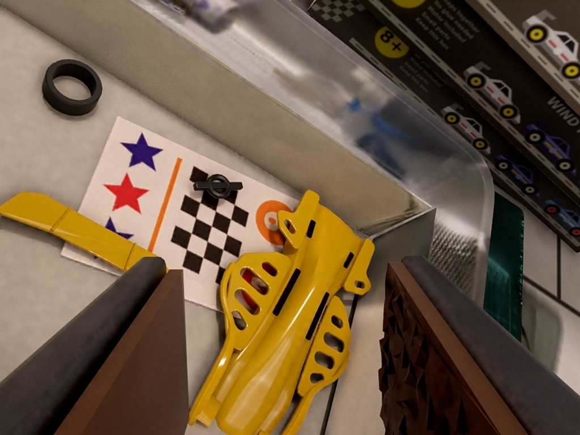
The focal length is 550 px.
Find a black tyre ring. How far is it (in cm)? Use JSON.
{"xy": [61, 104], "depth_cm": 20.9}
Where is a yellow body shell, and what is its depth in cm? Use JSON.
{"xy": [326, 247], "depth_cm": 23.9}
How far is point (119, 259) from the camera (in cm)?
19.8
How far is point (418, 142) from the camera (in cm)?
29.8
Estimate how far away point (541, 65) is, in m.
0.266
